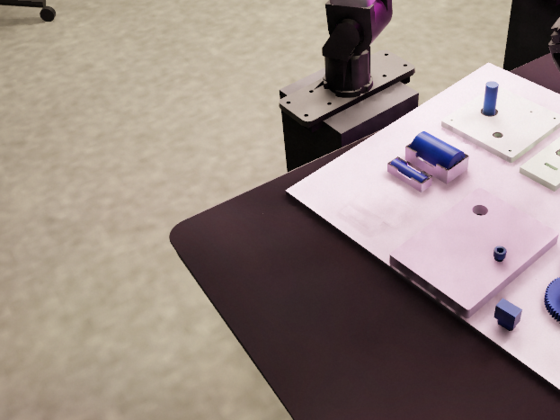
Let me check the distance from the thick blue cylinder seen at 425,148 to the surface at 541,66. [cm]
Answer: 28.9
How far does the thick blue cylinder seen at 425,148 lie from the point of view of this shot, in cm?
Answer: 88.5
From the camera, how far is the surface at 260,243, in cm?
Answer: 84.1
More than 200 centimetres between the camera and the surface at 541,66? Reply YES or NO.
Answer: NO.
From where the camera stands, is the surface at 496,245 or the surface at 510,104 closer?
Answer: surface at 496,245
